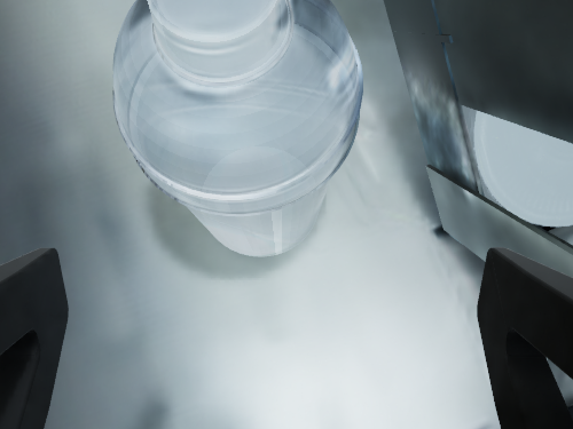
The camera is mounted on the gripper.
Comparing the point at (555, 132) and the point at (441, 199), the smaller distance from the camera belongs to the point at (555, 132).
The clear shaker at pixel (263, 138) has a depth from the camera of 0.222 m.
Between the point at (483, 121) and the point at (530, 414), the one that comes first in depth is the point at (530, 414).
